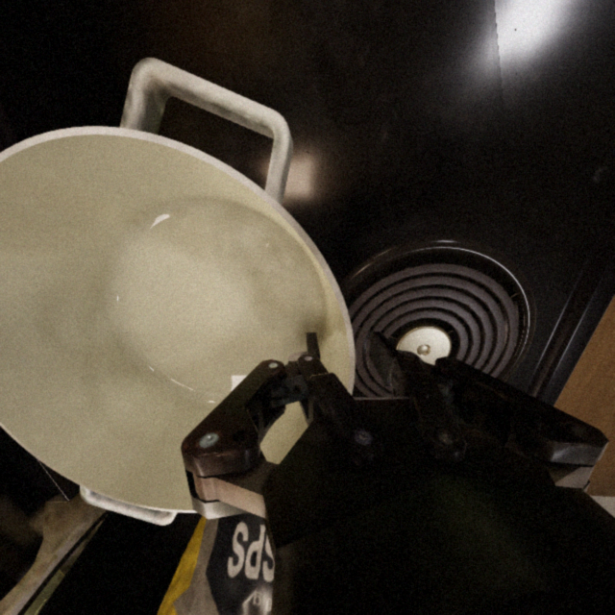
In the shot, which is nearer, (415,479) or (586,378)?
(415,479)

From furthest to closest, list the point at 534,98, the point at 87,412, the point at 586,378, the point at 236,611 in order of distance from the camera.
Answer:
1. the point at 586,378
2. the point at 236,611
3. the point at 87,412
4. the point at 534,98

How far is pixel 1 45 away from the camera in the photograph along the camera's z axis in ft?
0.570

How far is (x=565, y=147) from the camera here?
0.177m

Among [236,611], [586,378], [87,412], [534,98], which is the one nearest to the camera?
[534,98]

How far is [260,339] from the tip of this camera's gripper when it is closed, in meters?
0.105

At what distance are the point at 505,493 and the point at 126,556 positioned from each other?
0.538 meters

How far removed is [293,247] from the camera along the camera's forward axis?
0.211 metres

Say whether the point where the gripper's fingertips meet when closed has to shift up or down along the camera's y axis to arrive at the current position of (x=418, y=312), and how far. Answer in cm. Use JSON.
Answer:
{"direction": "up", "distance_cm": 2.2}

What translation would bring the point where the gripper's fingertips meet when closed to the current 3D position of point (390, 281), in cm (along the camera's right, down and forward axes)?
(5.2, -5.2, 4.4)

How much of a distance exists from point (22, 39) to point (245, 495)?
1.117 feet

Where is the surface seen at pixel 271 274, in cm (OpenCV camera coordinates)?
(-3.5, -3.2, 22.1)

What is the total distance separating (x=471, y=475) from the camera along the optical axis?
0.207ft

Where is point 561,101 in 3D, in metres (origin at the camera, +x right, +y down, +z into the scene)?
(0.186, -0.151, 0.166)

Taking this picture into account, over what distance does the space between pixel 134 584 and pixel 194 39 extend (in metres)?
0.607

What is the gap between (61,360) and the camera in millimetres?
190

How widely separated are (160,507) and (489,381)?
236mm

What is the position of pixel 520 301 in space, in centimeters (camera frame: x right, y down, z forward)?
(21.0, -0.6, 22.5)

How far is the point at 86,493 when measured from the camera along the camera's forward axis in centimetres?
18.1

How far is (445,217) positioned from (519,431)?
0.590ft

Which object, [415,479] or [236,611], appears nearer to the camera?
[415,479]

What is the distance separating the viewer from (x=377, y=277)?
0.776ft

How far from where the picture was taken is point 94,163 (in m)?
0.125

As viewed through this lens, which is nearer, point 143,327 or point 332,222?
point 332,222

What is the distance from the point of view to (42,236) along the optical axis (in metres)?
0.154

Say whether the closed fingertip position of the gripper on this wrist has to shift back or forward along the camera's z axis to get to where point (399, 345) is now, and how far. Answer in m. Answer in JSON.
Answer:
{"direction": "forward", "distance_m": 0.073}

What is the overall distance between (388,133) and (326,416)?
211 mm
